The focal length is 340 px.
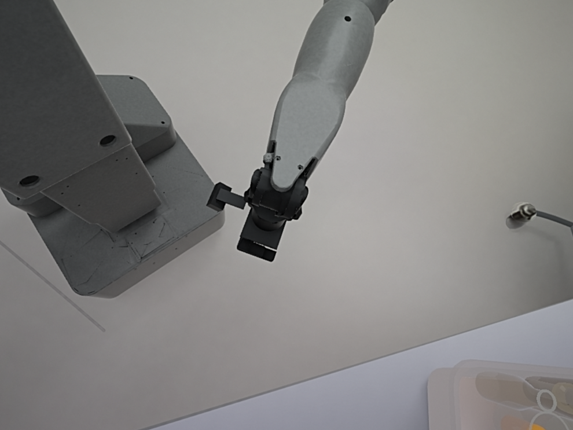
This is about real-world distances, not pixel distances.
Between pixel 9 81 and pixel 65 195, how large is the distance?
1.221 ft

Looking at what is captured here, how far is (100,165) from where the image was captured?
0.64 metres

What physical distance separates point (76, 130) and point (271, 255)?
0.34m

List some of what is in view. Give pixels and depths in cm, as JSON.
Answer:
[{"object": "small clear bottle", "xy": [493, 385], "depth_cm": 45.3}]

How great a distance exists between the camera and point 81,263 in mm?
944

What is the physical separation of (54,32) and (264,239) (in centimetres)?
37.4

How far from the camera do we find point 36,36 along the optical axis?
1.016 feet

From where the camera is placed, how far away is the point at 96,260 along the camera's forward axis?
0.95 meters

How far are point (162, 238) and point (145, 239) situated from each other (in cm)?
5.0

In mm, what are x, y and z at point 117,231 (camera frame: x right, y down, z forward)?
(-506, 49, 987)

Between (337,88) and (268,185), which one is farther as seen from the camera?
(337,88)

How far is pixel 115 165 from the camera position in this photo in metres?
0.67

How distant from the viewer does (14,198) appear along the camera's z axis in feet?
2.81

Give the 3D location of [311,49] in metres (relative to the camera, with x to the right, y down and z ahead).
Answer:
(0.035, -0.239, 0.481)

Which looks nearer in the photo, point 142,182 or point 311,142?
point 311,142

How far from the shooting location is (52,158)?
17.99 inches

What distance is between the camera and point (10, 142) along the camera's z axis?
1.281 ft

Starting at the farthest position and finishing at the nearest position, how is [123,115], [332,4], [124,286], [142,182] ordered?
1. [124,286]
2. [123,115]
3. [142,182]
4. [332,4]
